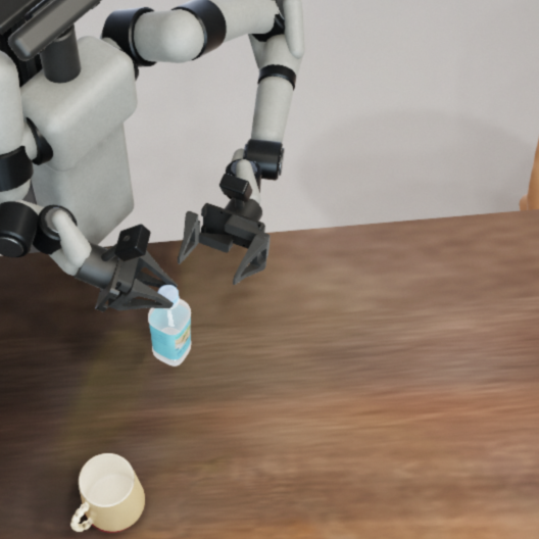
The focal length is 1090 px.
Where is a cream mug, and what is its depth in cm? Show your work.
Pixel: (117, 486)
Edges: (107, 453), (107, 530)
Span in the image = 530 - 453 = 77 px
Physical span ≈ 11.4 cm
Distance = focal length × physical span / span in the image = 1090 × 11.4 / 77 = 161.4 cm
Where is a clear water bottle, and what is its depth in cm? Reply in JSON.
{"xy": [178, 335], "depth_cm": 162.4}
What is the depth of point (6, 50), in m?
1.703
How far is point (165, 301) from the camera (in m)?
1.566
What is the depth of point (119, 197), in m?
1.969
